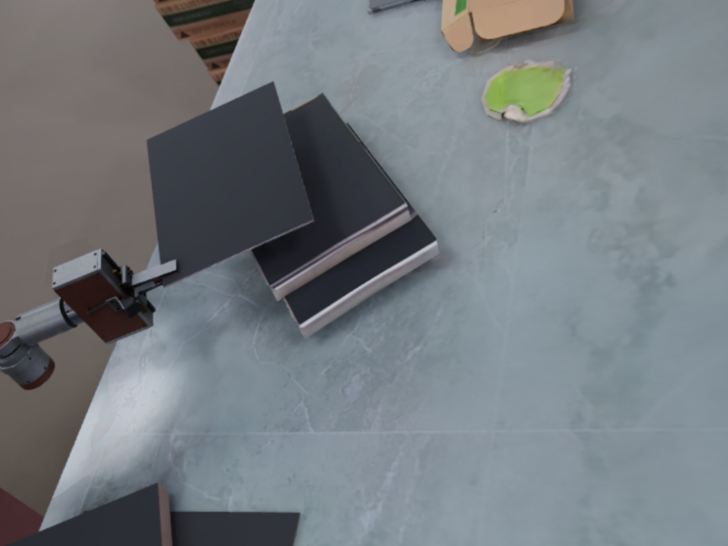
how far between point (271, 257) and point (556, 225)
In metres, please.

0.46 meters

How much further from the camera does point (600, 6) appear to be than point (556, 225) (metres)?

0.29 meters

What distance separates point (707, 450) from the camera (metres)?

1.21 meters

